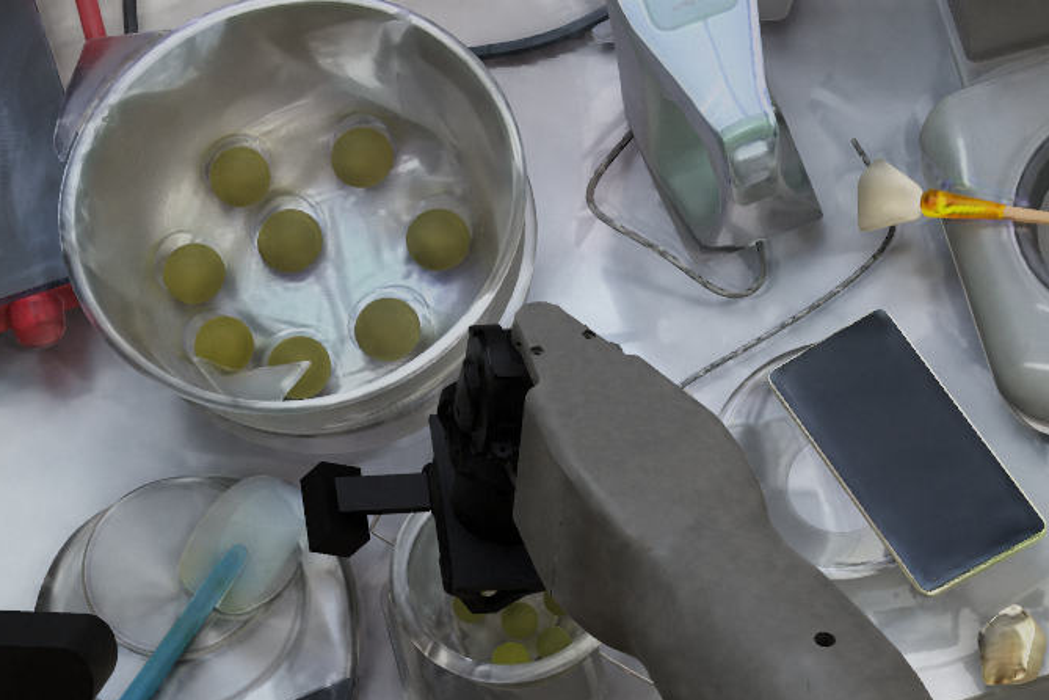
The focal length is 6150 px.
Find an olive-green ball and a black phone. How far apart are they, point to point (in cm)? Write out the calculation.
Olive-green ball: at (294, 234), depth ≈ 339.3 cm
Black phone: at (856, 397), depth ≈ 336.4 cm
Gap across the image ≈ 32.3 cm
Depth gap = 339.3 - 336.4 = 2.9 cm
Straight-line distance = √(gap across the image² + depth gap²) = √(32.3² + 2.9²) = 32.4 cm
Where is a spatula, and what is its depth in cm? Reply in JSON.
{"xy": [246, 517], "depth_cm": 338.9}
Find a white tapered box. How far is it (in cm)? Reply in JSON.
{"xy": [693, 162], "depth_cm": 345.5}
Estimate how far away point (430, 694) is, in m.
3.373
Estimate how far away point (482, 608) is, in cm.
327.6
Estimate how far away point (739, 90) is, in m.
3.303
